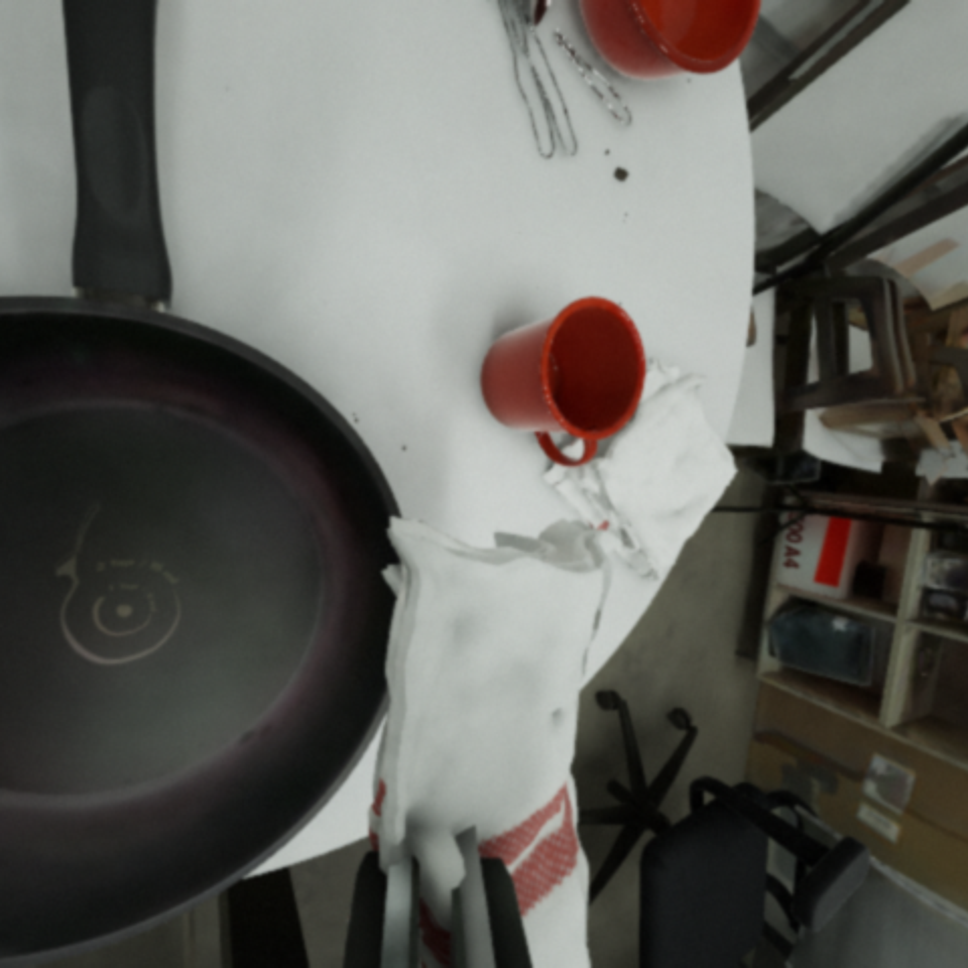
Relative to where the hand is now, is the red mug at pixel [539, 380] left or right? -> Right.
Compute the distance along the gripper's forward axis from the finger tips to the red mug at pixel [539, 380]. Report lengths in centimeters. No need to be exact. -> 19 cm.
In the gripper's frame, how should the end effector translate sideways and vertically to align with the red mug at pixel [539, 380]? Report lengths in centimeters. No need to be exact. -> 7 cm right / 14 cm up.
